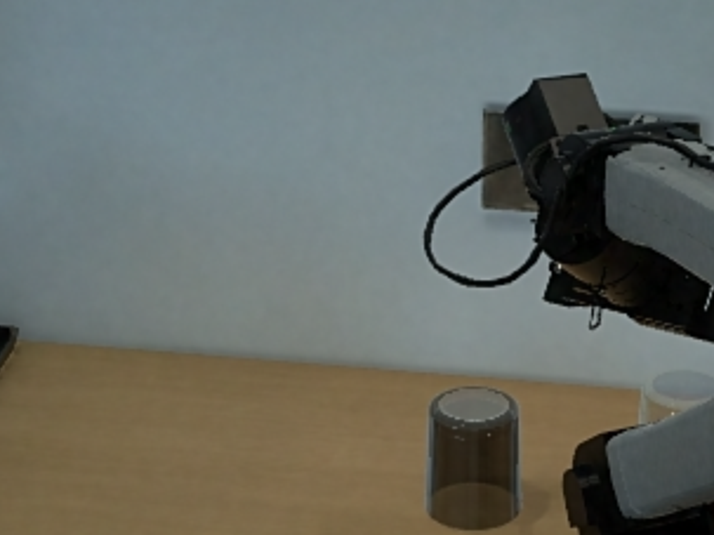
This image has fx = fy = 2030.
**wondering how long the translucent cup located at (465,444) is
(in feet) Leave out the unit.**
0.3

**Any idea how wide the translucent cup located at (465,444) is, in feet? Leave out the unit.**
0.2

**Give me the depth of the translucent cup located at (465,444). (in feet) Leave out the unit.**
4.8

